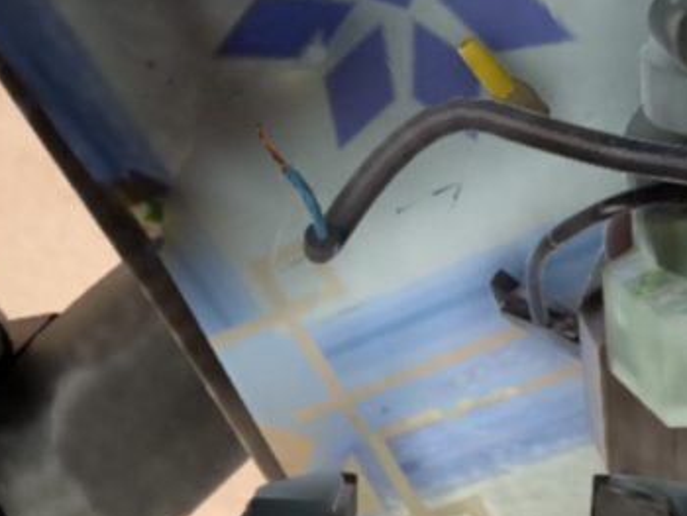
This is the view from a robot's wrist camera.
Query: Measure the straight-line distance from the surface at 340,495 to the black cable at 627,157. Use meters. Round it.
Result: They're about 0.12 m apart.
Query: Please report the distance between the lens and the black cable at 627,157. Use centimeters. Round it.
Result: It's 22 cm away.
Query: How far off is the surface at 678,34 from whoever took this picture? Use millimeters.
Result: 220 mm.
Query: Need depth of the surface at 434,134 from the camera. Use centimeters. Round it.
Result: 23 cm or so.
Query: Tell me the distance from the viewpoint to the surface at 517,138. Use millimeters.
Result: The depth is 226 mm.
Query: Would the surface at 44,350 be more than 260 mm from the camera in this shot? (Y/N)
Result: Y
